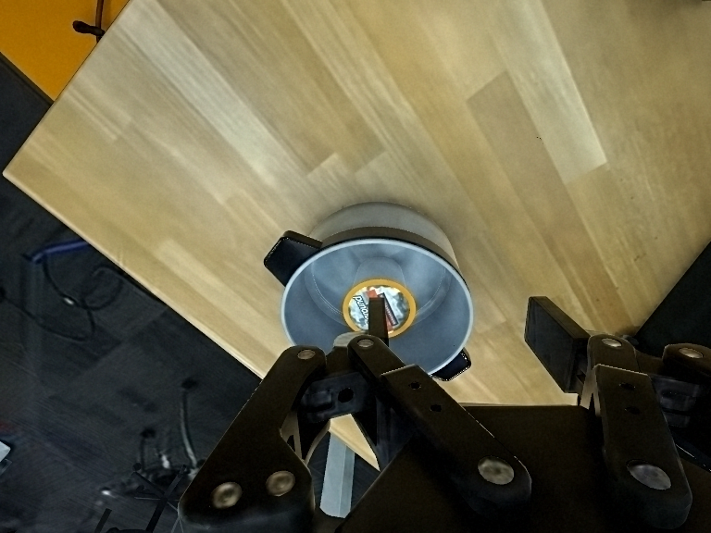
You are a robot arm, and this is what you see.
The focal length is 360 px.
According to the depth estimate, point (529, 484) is 62 mm from the camera.
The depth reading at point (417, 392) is 86 mm.
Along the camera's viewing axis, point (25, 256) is 1243 mm out.
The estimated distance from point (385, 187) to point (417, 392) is 183 mm.
